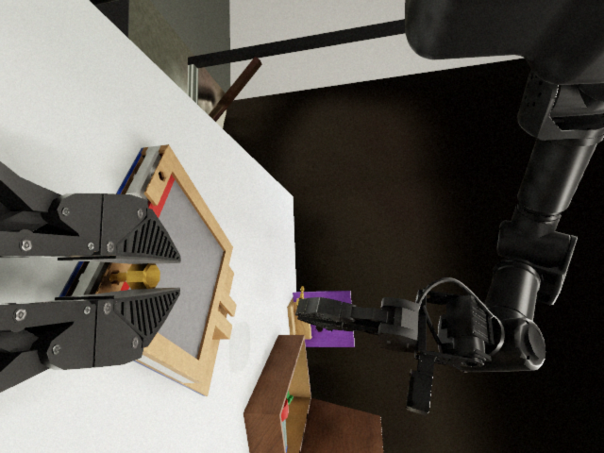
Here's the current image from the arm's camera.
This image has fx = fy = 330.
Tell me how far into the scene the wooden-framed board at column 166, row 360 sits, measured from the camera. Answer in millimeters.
242 mm
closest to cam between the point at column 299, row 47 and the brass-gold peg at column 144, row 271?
The brass-gold peg at column 144, row 271
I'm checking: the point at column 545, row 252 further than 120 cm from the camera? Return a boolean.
False
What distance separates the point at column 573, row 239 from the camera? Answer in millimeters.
620 mm
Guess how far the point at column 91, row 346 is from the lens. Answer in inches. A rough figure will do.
5 in
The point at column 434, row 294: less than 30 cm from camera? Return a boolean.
False
